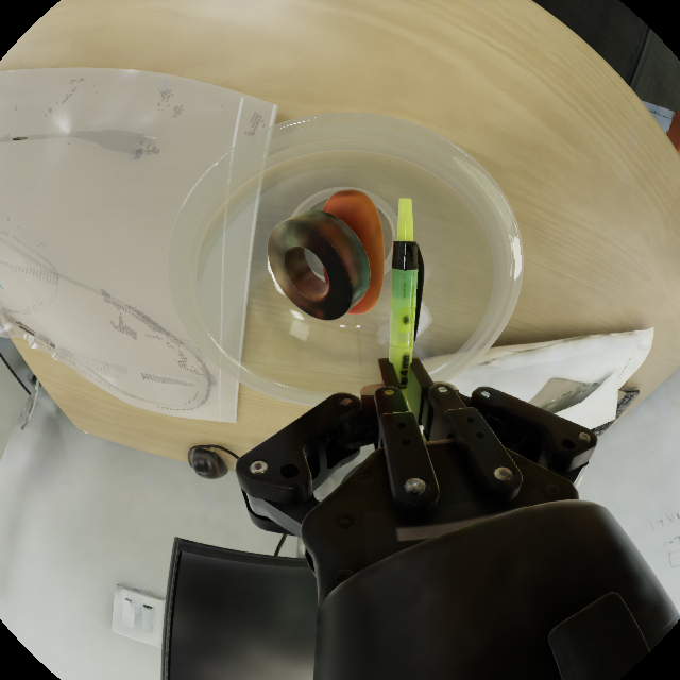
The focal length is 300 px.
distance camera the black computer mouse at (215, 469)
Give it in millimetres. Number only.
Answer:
460
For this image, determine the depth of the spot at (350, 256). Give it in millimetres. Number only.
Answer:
150
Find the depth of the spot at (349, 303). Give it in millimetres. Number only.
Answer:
164
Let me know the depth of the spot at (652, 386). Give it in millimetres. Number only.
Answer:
371
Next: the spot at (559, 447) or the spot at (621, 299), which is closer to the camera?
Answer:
spot at (559, 447)
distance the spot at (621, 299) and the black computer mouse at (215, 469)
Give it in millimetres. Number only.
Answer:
627
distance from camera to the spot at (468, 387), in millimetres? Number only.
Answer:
258
